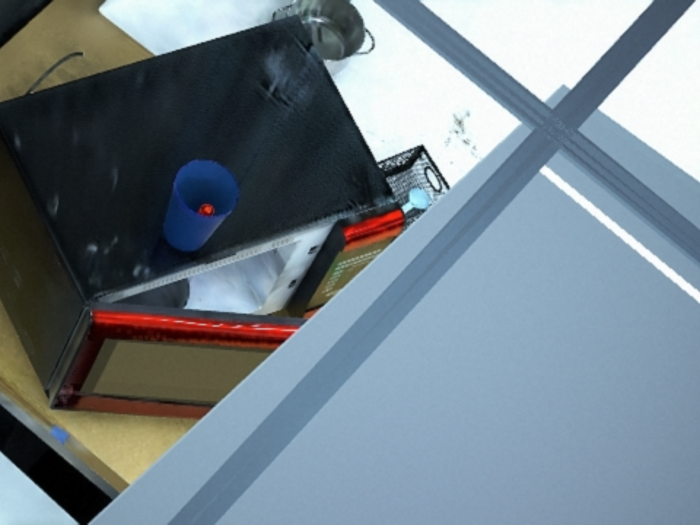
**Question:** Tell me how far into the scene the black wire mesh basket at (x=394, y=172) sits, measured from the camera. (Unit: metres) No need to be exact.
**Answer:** It's roughly 4.9m from the lens.

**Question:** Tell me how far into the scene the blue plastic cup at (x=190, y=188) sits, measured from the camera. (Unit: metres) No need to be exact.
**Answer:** It's roughly 4.4m from the lens.

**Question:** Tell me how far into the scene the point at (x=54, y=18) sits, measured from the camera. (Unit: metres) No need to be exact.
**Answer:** It's roughly 4.9m from the lens.

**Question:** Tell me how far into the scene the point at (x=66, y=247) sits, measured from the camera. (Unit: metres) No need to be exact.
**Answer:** It's roughly 4.4m from the lens.

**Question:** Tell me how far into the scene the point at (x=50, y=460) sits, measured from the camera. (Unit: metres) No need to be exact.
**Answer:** It's roughly 5.4m from the lens.

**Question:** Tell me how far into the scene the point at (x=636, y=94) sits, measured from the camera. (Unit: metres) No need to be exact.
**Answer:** It's roughly 5.1m from the lens.

